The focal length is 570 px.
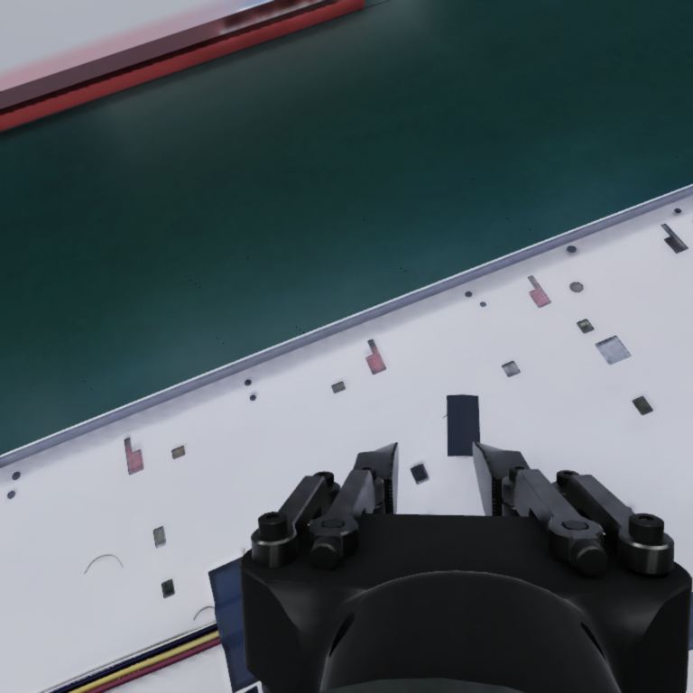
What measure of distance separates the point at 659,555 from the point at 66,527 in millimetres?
258

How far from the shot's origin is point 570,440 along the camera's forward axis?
10.36 inches

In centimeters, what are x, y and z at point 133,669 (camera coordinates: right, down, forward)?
(-8.7, 13.3, 23.4)

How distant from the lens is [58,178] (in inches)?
22.92

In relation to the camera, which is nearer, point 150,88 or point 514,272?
point 514,272

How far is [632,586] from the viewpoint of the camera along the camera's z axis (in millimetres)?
110

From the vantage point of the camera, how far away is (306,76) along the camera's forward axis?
620mm

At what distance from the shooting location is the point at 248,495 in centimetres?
26.9

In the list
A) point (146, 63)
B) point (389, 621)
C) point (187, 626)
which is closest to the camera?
point (389, 621)

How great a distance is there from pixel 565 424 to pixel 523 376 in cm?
3.0

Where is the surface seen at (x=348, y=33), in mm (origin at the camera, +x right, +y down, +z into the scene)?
(3, -360, 658)

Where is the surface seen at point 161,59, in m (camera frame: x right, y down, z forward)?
(-0.212, -0.328, 0.653)

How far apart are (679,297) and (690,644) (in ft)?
0.54

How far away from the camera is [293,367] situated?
0.30 m

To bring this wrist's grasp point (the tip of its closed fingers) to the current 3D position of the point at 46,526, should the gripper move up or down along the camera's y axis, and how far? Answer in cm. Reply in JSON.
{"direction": "down", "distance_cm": 4.4}

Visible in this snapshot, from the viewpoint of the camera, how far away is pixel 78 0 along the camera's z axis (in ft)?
2.38

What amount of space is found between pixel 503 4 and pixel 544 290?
0.49 metres

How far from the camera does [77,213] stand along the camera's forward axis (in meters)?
0.54

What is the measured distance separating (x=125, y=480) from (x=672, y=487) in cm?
25.2

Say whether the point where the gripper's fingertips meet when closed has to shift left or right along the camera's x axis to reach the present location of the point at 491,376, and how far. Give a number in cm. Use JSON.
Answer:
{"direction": "right", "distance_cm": 3.6}

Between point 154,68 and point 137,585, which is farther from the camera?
point 154,68

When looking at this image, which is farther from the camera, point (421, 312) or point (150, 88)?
point (150, 88)

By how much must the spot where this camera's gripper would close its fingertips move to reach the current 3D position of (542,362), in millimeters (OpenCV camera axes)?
(61, -35, 50)

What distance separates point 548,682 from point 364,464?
0.12m

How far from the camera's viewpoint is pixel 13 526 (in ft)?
0.91

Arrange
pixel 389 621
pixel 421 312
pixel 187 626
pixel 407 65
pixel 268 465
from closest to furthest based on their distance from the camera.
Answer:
pixel 389 621
pixel 187 626
pixel 268 465
pixel 421 312
pixel 407 65

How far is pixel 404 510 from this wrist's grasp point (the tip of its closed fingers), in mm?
39
